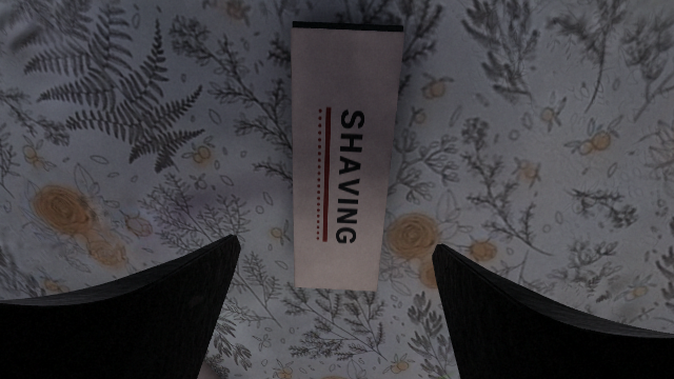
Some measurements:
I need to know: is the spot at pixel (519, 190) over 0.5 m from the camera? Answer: No
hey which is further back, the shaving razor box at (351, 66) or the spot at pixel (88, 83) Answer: The spot at pixel (88, 83) is farther.
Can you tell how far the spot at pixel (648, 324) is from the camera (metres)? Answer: Around 0.265 m.
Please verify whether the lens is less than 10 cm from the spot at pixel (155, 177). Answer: No
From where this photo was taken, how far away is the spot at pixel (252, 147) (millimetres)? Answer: Roughly 217 mm from the viewpoint.
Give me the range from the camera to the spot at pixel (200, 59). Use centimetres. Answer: About 19.7 cm.
